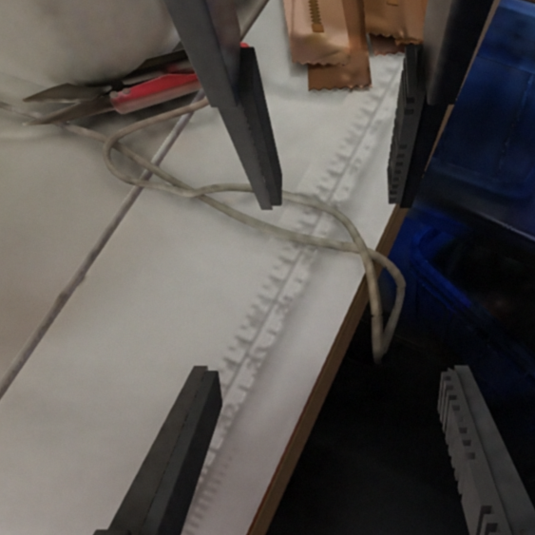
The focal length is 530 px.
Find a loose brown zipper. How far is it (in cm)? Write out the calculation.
Location: (313, 29)
Opposite edges: (287, 28), (345, 21)
Apparent span = sqrt((345 - 287)^2 + (28 - 21)^2) = 58 px
Physical span ≈ 3.2 cm
Depth = focal length * physical span / apparent span = 530 * 3.2 / 58 = 29.2 cm
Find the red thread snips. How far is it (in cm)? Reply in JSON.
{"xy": [160, 89], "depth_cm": 24.9}
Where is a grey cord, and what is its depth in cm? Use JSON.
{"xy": [360, 246], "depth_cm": 21.9}
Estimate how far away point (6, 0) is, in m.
0.217
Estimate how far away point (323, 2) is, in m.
0.277
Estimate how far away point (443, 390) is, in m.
0.133
